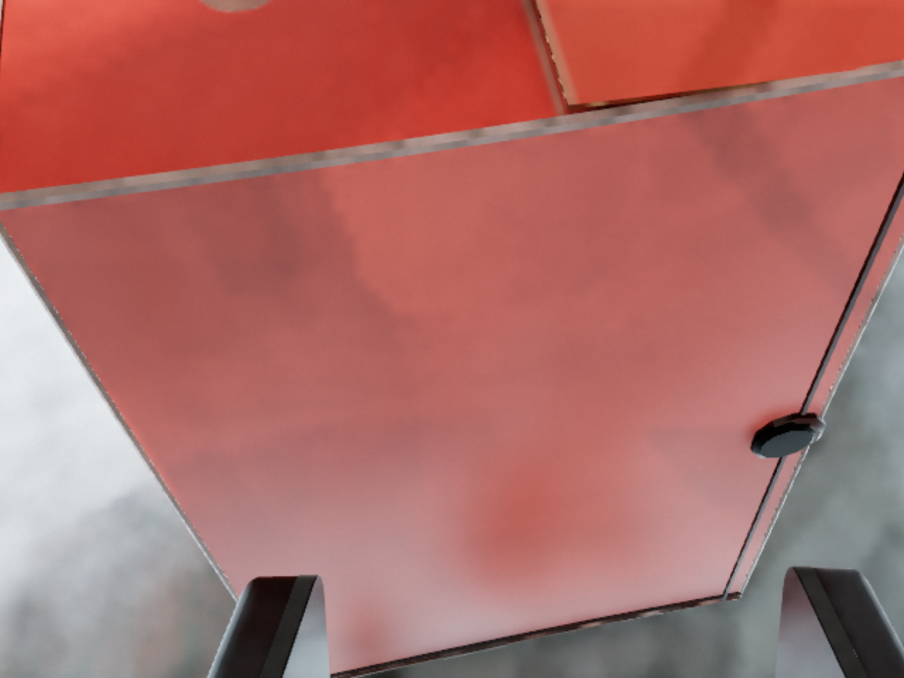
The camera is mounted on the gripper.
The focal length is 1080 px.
In the wrist view, how should the gripper be shifted to sit in line with point column 315, row 146? No need to be exact.
Answer:
Left: 0.02 m; up: 0.05 m
Determine the axial distance between the fingertips and point column 315, row 146. No need to be exact.
Answer:
0.02 m
In this image, how far are the gripper's fingertips from point column 95, row 86? No need to be exact.
Answer:
0.08 m
How far forward is point column 675, row 260, measured from the fingertips along where the gripper points? No need to be exact.
Answer:
0.04 m
gripper axis vs point column 675, row 260: inside 0.016 m?
Answer:
No
